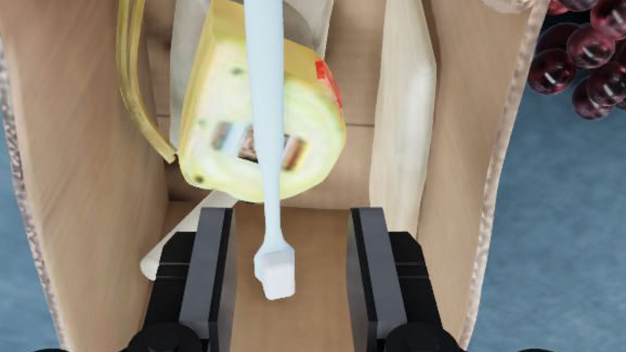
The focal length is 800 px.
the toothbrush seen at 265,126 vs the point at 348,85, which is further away the point at 348,85
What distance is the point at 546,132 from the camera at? about 42.1cm
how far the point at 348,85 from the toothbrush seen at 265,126 about 9.0cm
